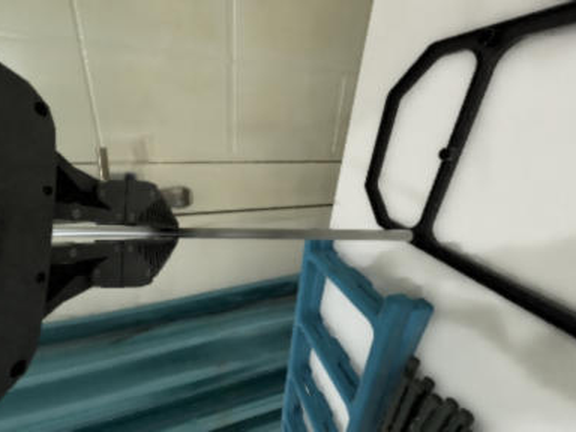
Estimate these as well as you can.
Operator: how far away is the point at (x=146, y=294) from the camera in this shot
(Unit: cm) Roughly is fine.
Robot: ~56 cm
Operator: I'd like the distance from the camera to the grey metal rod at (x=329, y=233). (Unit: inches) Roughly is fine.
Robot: ~8 in
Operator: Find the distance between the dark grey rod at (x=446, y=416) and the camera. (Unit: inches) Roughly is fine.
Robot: ~9 in
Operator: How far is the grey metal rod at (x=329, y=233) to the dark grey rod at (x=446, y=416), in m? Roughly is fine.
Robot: ~0.21 m
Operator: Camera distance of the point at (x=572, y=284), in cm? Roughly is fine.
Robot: ~17 cm
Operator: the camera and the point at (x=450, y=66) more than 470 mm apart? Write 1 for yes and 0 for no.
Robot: 0
